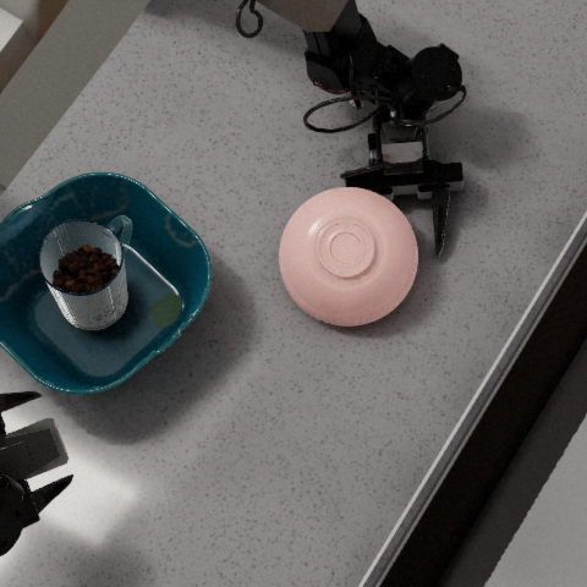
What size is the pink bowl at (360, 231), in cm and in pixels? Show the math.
Real size ≈ 14.4 cm
Edge pixels: (348, 187), (348, 326)
Size in pixels = 326 − 187 = 139 px
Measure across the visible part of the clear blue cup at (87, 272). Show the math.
Real size ≈ 8.4 cm
Edge pixels: (40, 272), (125, 272)
Size in pixels = 125 − 40 = 85 px
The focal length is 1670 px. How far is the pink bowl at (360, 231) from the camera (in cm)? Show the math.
Distance from the camera = focal length × real size / size in pixels = 1670 × 14.4 / 139 = 173.0 cm
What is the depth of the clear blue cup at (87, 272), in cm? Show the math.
Distance from the camera = focal length × real size / size in pixels = 1670 × 8.4 / 85 = 165.0 cm
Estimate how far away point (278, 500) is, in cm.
168.3
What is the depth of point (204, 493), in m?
1.685
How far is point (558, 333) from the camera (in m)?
2.215
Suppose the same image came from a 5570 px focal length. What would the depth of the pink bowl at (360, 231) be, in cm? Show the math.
Distance from the camera = focal length × real size / size in pixels = 5570 × 14.4 / 139 = 577.0 cm
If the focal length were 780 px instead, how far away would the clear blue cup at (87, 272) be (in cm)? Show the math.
Distance from the camera = focal length × real size / size in pixels = 780 × 8.4 / 85 = 77.1 cm
